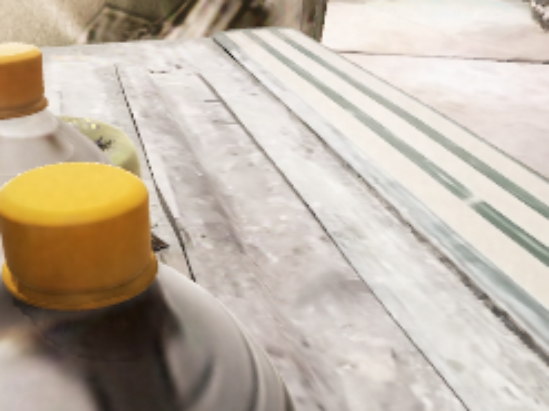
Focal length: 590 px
Hey, which is nearer the camera, the spot at pixel (114,267) or the spot at pixel (405,321)?
The spot at pixel (114,267)
How far is the spot at pixel (347,338) from where the picture was taken? (Unit: cm)
51.9 cm
am i right that the spot at pixel (165,14) is further from camera than the spot at pixel (63,267)
Reply YES or NO.
YES
Tell me how far into the scene the spot at pixel (254,58) sits, measured from the camera. (Unit: cm)
131.7 cm
